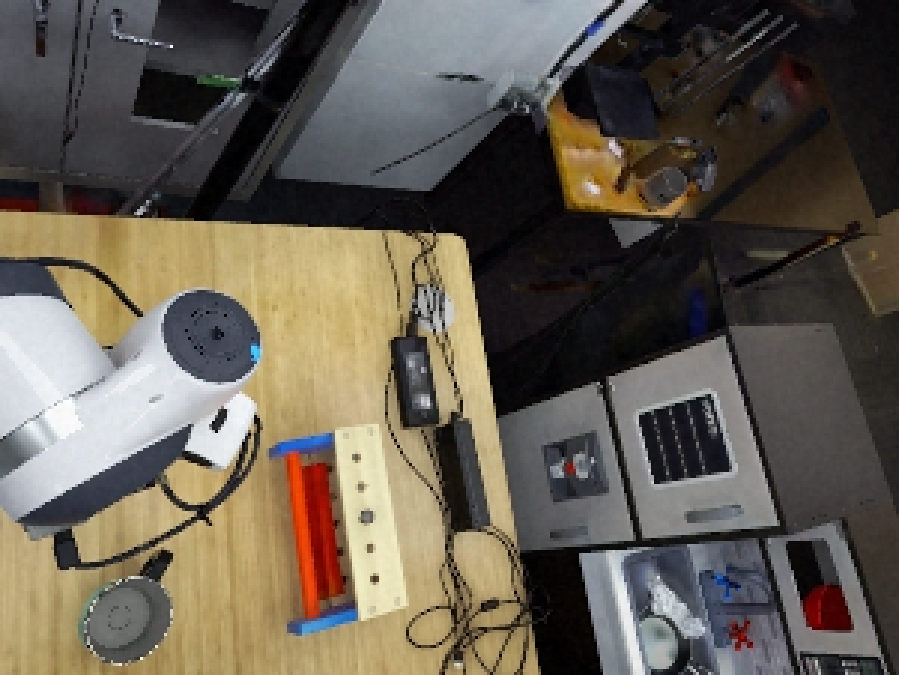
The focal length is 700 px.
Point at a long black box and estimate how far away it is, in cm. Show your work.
Location: (464, 464)
Edges: (451, 421), (473, 531)
Span in pixels = √((473 − 451)² + (531 − 421)²) = 112 px
Real span ≈ 17.4 cm
Depth = focal length × real span / span in pixels = 700 × 17.4 / 112 = 108.7 cm
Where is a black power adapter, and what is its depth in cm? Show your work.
Location: (416, 386)
Edges: (408, 337), (421, 426)
Span in pixels = √((421 − 408)² + (426 − 337)²) = 90 px
Real span ≈ 15.1 cm
Depth = focal length × real span / span in pixels = 700 × 15.1 / 90 = 117.4 cm
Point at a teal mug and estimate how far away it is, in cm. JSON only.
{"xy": [135, 628], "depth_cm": 86.2}
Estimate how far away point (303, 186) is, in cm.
213.0
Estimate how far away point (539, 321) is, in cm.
245.2
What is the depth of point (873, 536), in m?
1.072
